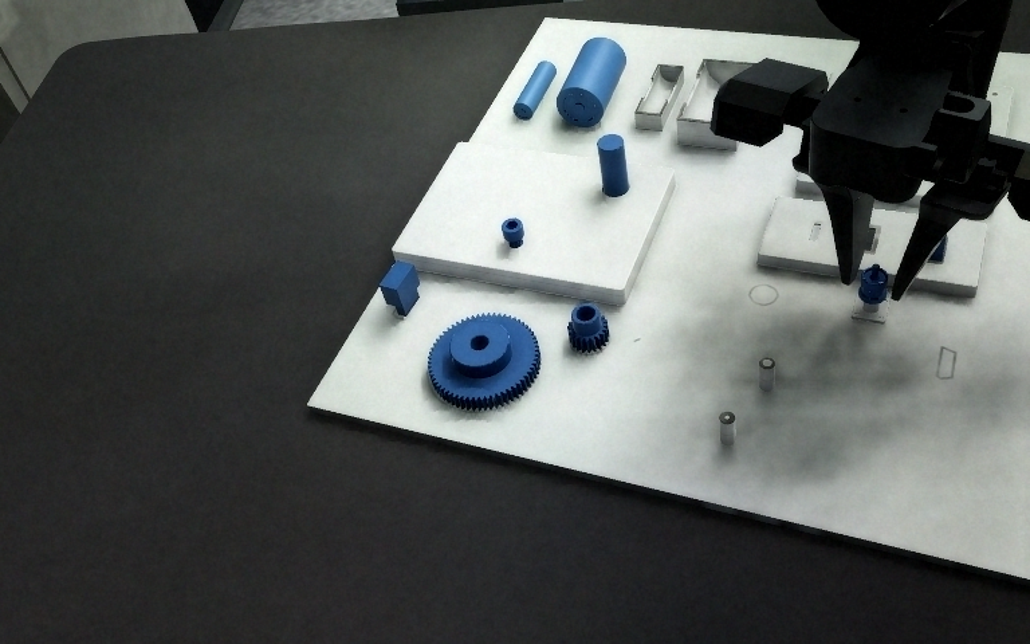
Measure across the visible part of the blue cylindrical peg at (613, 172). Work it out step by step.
True size ≈ 4.0 cm
Opposite edges: (609, 134), (617, 197)
Size in the image = √((617 - 609)² + (197 - 134)²) = 64 px
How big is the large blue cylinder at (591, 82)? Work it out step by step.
True size ≈ 6.6 cm
Opposite edges: (571, 123), (613, 40)
Size in the image = √((613 - 571)² + (123 - 40)²) = 93 px
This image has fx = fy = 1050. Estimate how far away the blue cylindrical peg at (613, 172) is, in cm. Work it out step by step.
Distance from the camera = focal length · true size / size in the image = 1050 · 4.0 / 64 = 65.6 cm
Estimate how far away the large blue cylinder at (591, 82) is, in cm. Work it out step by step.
Distance from the camera = focal length · true size / size in the image = 1050 · 6.6 / 93 = 74.5 cm
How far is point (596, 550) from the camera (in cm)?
50.9
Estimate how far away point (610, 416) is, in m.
0.553
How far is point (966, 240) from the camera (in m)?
0.580
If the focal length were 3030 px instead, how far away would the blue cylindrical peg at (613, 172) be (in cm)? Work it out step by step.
Distance from the camera = focal length · true size / size in the image = 3030 · 4.0 / 64 = 189.4 cm
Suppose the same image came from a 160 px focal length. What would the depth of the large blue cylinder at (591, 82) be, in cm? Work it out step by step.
Distance from the camera = focal length · true size / size in the image = 160 · 6.6 / 93 = 11.4 cm
